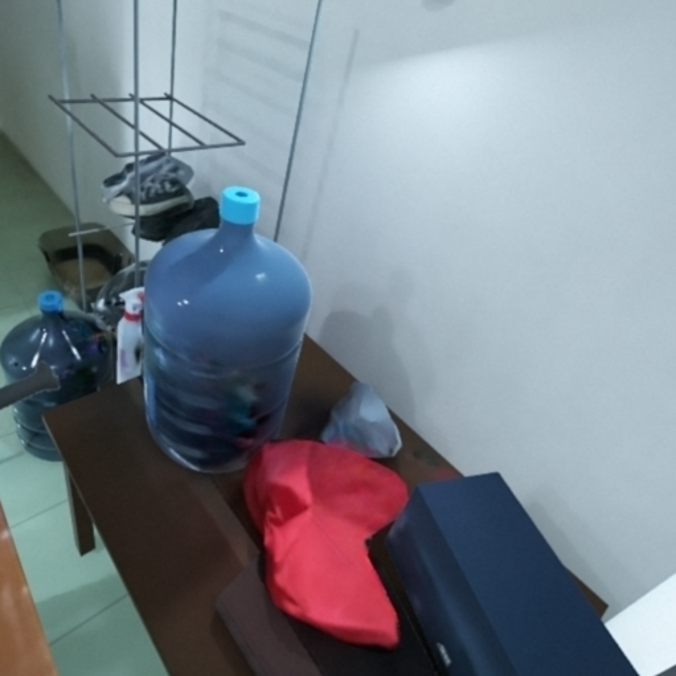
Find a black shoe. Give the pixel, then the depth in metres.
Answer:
[172, 225], 1.209 metres

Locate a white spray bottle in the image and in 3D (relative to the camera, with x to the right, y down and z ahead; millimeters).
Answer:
(128, 353), at (-453, 35, 993)

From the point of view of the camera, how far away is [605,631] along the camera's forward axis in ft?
2.192

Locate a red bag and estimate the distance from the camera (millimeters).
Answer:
[338,512], 799 millimeters

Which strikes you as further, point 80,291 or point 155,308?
point 80,291

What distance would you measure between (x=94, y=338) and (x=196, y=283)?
74.5 cm

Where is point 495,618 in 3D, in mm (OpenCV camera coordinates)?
(182, 333, 639)

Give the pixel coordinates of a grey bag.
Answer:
(371, 438)

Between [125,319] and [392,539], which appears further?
[125,319]

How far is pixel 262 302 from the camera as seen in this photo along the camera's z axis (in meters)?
0.695

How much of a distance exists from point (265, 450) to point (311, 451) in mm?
91

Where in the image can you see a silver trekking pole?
[42,382]

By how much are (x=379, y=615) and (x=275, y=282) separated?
488 mm

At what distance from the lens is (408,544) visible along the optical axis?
0.787 m

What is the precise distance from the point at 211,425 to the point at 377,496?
303 mm

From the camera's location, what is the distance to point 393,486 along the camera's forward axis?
87.3cm

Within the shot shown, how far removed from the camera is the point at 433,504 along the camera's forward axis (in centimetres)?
73.7

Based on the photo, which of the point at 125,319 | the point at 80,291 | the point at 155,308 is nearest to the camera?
the point at 155,308

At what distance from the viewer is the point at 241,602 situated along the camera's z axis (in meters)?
0.722

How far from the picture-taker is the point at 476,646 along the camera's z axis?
25.96 inches

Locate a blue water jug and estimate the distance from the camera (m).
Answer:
(233, 300), 0.677 m

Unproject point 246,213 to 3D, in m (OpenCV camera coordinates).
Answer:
(-0.134, -0.181, 0.677)

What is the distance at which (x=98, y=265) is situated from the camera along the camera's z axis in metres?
2.020
